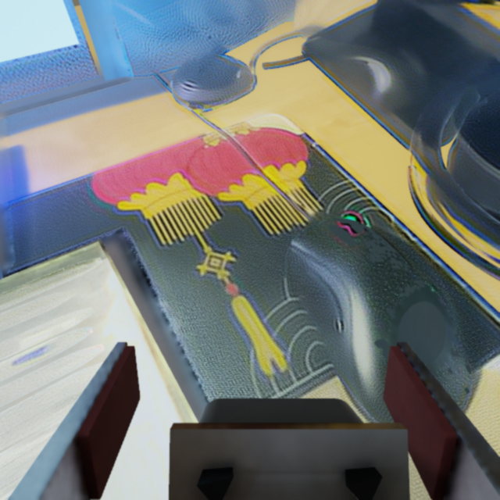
Q: Should the jaws be shifted right to match up with the black headset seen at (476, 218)? (yes/no)
A: Yes.
Q: After a 600 millimetres push forward along its pointing axis, is the end effector still shy of the thin curved cable seen at (261, 48)? (yes/no)
A: No.
Q: what sideways move puts the gripper in line with the surface at (168, 336) (millimetres)? Tell me briefly.
A: 50 millimetres left or so.
Q: Give me the range from the camera to the black headset. Give it in millimetres. Tell me briefly.
A: 238 millimetres from the camera.
Q: In the end effector's frame, what is the left/right and up/down move toward the surface at (355, 32) (millimetres)? Tell me briefly.
A: Roughly 94 millimetres right and 166 millimetres up.
Q: Need the left-right offset of the surface at (58, 56) wrt the fingertips. Give it in millimetres. Tell me briefly.
A: My estimate is 150 millimetres left.
Q: Along the direction of approach, how far does the surface at (355, 32) lie ahead of the tips (millimetres)? Tell me briefly.
A: Roughly 282 millimetres.
